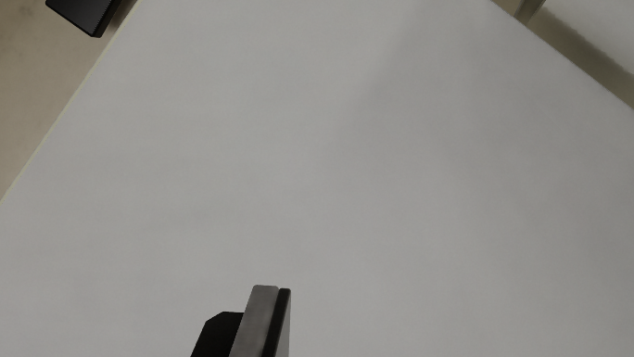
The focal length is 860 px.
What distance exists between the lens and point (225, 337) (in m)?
0.140

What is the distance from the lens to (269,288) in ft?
0.496

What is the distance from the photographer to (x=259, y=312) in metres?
0.141

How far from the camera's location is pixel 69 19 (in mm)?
1108

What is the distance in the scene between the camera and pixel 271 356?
0.127m

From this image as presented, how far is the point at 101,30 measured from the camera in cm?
111.5

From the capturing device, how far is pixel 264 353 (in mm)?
127

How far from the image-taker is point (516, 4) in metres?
0.520

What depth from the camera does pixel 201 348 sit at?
136 mm
